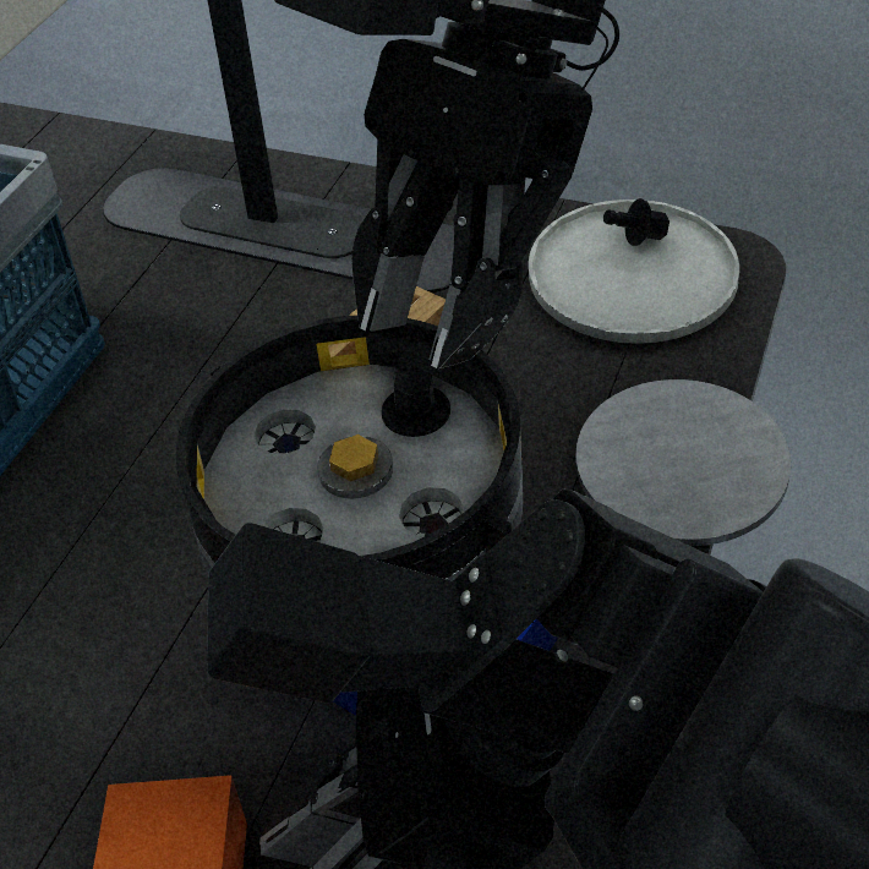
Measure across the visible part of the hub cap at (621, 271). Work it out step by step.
Physical span ≈ 14.2 cm
Edges: (528, 271), (738, 271)
Span in the image = 738 − 528 = 210 px
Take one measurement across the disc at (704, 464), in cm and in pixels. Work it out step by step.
Physical span ≈ 12.4 cm
Edges: (592, 413), (782, 501)
Span in the image = √((782 − 592)² + (501 − 413)²) = 209 px
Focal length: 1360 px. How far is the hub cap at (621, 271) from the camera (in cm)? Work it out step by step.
Depth = focal length × physical span / span in the image = 1360 × 14.2 / 210 = 92.0 cm
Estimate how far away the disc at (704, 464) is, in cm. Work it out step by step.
Depth = focal length × physical span / span in the image = 1360 × 12.4 / 209 = 80.7 cm
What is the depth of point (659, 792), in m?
0.387
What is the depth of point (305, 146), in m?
2.239
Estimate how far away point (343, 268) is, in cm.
92.6
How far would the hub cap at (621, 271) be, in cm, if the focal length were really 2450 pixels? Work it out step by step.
Depth = focal length × physical span / span in the image = 2450 × 14.2 / 210 = 165.7 cm
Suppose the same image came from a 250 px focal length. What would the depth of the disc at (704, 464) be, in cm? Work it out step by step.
Depth = focal length × physical span / span in the image = 250 × 12.4 / 209 = 14.8 cm
